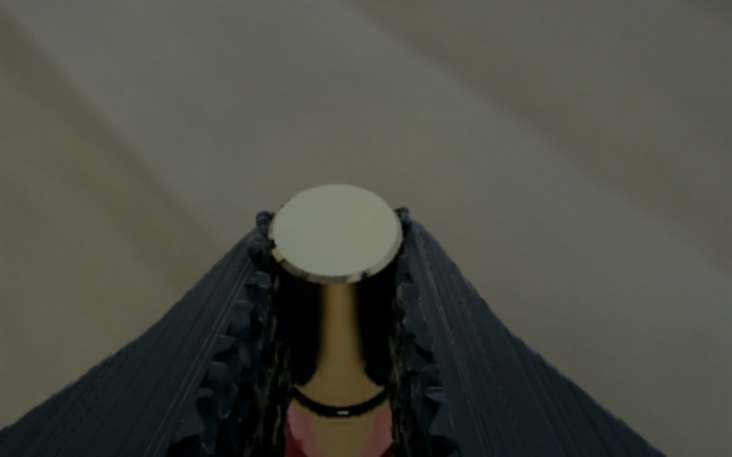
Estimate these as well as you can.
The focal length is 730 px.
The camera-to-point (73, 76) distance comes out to 0.23 meters.
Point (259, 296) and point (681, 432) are 0.12 meters apart.
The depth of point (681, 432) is 0.16 meters.
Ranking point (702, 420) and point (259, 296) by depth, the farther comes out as point (702, 420).
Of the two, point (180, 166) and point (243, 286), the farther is point (180, 166).
